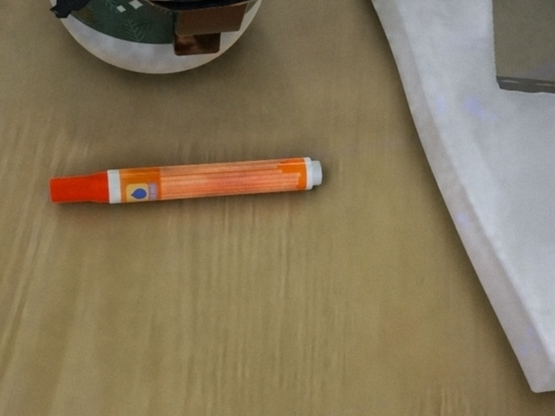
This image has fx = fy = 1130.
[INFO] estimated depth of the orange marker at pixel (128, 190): 21.3 inches.
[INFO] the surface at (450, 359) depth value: 20.8 inches.
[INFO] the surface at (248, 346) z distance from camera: 20.5 inches.
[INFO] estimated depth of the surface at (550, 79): 22.3 inches.
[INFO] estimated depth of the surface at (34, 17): 23.9 inches.
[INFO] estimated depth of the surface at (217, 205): 22.0 inches.
